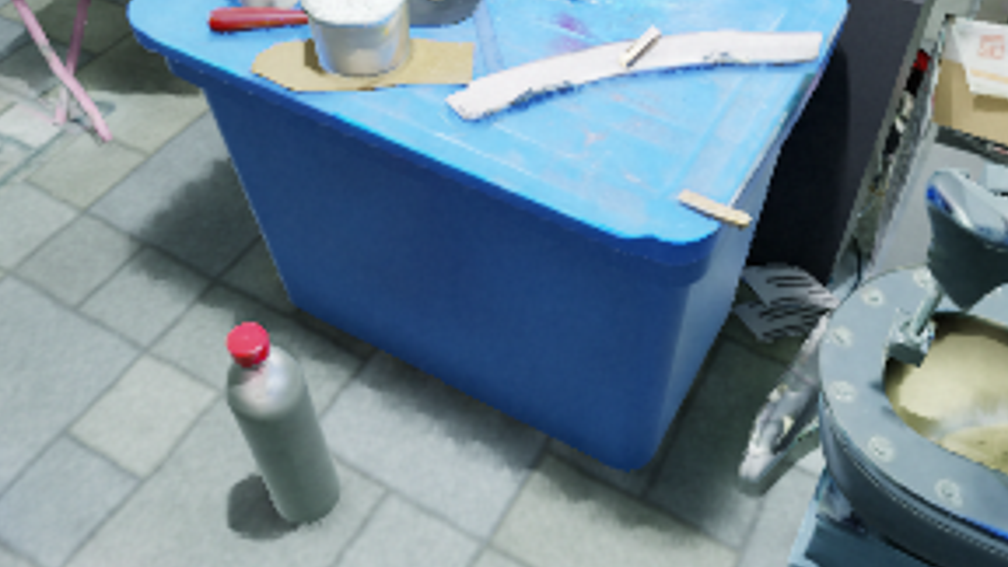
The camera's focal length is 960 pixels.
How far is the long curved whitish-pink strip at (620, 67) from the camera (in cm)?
93.2
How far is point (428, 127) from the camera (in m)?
0.853
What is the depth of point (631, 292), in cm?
88.0
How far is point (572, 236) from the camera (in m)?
0.839
